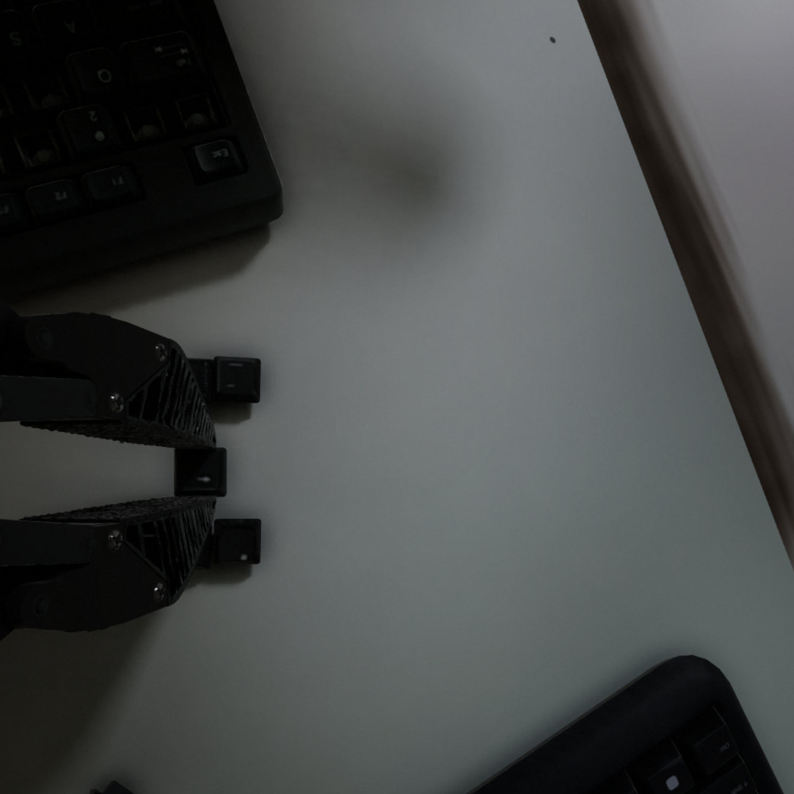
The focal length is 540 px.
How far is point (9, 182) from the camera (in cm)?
18.7
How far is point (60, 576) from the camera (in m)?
0.11
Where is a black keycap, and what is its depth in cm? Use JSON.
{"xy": [243, 541], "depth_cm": 21.1}
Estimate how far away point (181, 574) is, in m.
0.16
